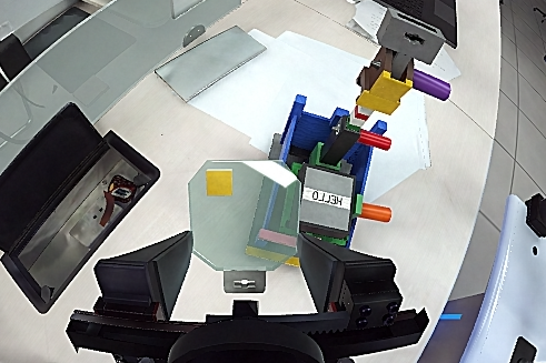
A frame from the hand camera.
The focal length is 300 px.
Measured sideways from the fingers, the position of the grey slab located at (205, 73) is 0.063m to the left.
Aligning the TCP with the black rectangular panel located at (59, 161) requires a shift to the left.
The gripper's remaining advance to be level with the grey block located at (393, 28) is 0.010m.
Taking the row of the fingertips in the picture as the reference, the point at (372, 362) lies below it.
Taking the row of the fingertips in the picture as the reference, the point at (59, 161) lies above it.
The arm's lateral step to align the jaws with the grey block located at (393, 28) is 0.095m to the right.
